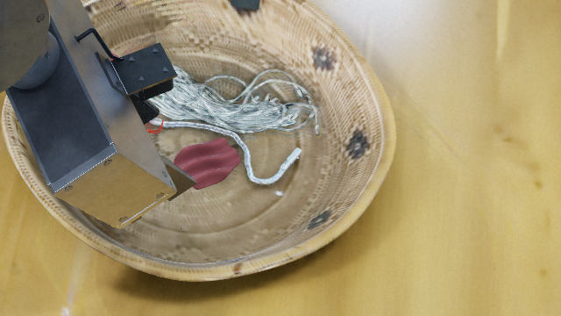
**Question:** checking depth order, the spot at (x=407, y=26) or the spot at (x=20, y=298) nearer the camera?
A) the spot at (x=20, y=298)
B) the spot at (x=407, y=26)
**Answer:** A

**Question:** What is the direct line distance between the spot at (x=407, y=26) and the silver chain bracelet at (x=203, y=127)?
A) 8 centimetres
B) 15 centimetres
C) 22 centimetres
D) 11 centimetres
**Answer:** C

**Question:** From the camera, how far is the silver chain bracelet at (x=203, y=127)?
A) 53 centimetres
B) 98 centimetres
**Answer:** B

